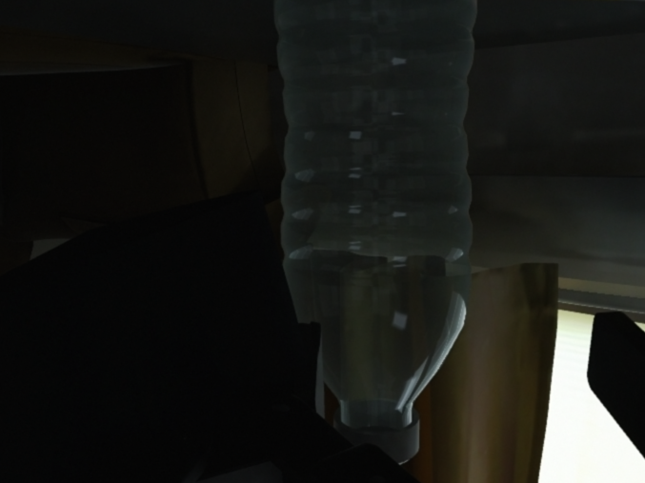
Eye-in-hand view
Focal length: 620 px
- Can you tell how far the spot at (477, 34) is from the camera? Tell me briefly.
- Roughly 548 millimetres.
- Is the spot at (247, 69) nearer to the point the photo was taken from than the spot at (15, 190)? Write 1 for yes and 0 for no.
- 1
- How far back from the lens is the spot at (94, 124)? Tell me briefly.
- Around 925 millimetres.
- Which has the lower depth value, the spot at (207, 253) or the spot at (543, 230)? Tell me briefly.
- The spot at (207, 253) is the nearer one.
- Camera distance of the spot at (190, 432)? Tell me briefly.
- Estimated at 110 millimetres.
